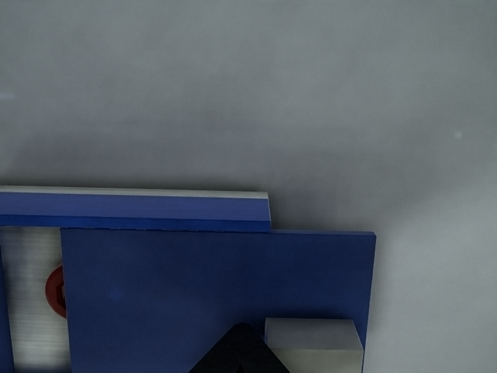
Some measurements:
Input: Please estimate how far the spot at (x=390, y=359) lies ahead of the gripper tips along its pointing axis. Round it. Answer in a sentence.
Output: The axial distance from the jaws to the spot at (x=390, y=359) is 3 cm.
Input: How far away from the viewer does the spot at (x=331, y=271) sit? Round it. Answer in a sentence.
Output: The camera is separated from the spot at (x=331, y=271) by 13 cm.
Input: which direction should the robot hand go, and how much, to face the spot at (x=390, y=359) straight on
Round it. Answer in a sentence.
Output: To face the spot at (x=390, y=359) head-on, the hand should translate 5 cm to the right and 2 cm down.
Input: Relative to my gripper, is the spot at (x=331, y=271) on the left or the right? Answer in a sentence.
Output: To grasp the spot at (x=331, y=271), the jaws have to slide right.
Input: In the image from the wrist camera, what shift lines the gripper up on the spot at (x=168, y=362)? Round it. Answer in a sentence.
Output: Aligning the claw with the spot at (x=168, y=362) in the tool frame takes 2 cm to the left and 1 cm down.
